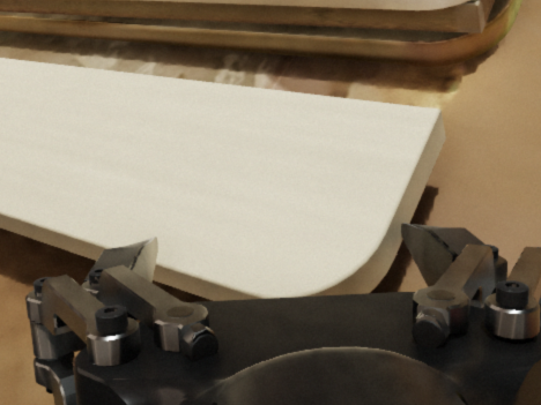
Compare the depth of the point at column 119, row 313 and the point at column 453, row 205. Which is farther? Answer: The point at column 453, row 205.
What distance is the point at column 1, row 364 from the camera at? Answer: Close to 310 millimeters.
Now determine: the point at column 315, row 70 or the point at column 176, row 322, which is farther from the camera? Answer: the point at column 315, row 70
Where along the depth axis is the point at column 72, row 156, counting from the camera? Answer: The depth is 307 millimeters.
